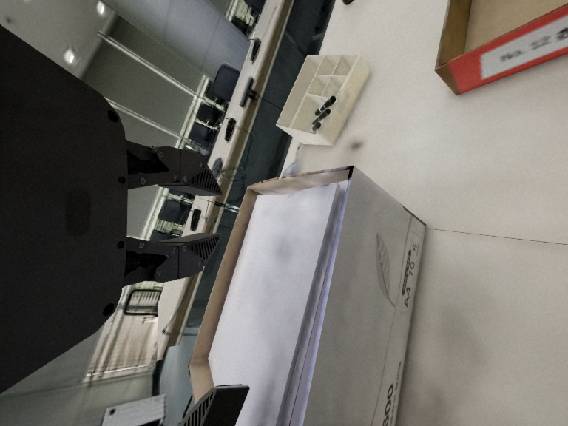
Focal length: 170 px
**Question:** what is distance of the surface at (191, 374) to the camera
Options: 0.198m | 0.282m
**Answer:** 0.282m

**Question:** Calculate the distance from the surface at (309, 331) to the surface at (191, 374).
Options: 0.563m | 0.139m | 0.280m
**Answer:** 0.280m

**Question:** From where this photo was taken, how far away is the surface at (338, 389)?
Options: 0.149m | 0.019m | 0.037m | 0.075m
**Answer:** 0.149m

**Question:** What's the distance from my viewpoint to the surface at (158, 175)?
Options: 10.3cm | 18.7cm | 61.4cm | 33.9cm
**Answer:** 10.3cm

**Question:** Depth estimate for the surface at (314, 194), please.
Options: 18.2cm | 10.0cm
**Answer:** 18.2cm

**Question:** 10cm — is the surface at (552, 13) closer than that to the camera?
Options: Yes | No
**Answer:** No

